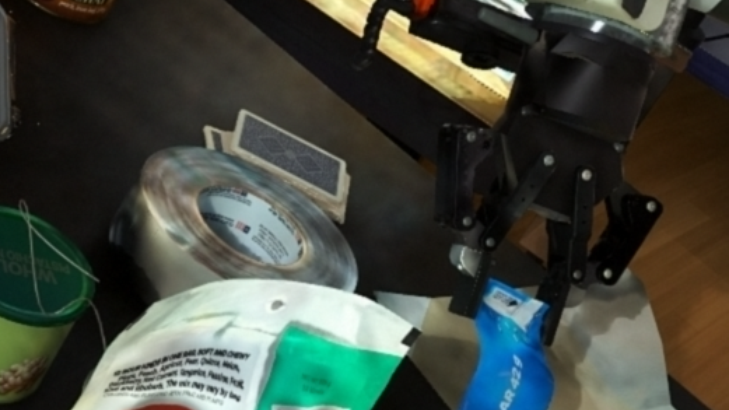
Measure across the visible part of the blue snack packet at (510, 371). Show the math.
Actual size ≈ 4.3 cm
Endpoints: (478, 365), (553, 379)
Size in pixels = √((553 − 478)² + (379 − 365)²) = 76 px
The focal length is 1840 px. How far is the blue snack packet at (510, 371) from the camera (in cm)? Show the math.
Depth = focal length × actual size / size in pixels = 1840 × 4.3 / 76 = 104.1 cm
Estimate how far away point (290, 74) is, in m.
1.490
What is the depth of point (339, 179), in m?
1.333
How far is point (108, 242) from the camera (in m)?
1.160
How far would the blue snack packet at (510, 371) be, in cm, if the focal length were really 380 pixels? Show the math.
Depth = focal length × actual size / size in pixels = 380 × 4.3 / 76 = 21.5 cm
